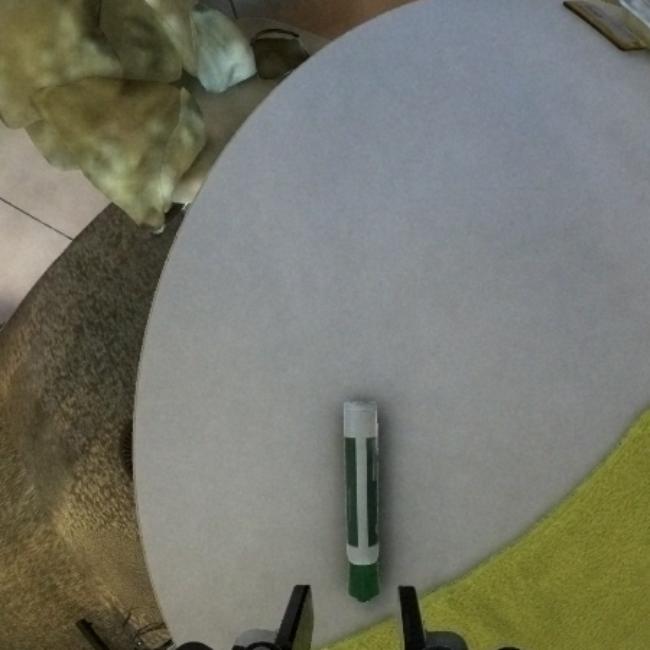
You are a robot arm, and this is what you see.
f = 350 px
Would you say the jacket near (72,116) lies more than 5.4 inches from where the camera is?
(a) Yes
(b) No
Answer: a
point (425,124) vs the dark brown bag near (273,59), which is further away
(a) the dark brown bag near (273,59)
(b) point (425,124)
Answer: a
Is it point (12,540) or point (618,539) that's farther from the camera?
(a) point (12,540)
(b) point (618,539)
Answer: a
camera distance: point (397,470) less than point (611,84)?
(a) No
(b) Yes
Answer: b
